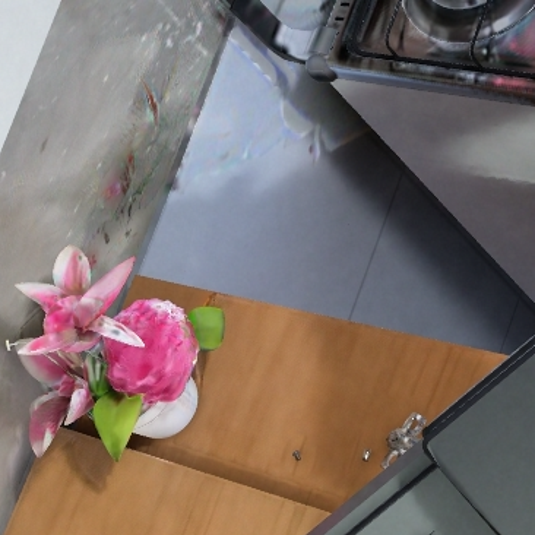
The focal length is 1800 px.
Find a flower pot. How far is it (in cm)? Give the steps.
Pixel: (139, 395)
Edge pixels: (5, 343), (192, 372)
Apparent size = √((192 - 5)² + (372 - 343)²) = 189 px
Physical size ≈ 14.8 cm
Depth = focal length × physical size / apparent size = 1800 × 14.8 / 189 = 141.0 cm
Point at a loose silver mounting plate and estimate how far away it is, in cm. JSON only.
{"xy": [407, 436], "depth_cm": 136.9}
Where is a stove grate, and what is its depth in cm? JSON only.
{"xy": [354, 40], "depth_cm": 158.7}
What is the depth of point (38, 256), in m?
1.498
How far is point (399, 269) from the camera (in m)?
1.979
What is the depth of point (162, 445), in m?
1.489
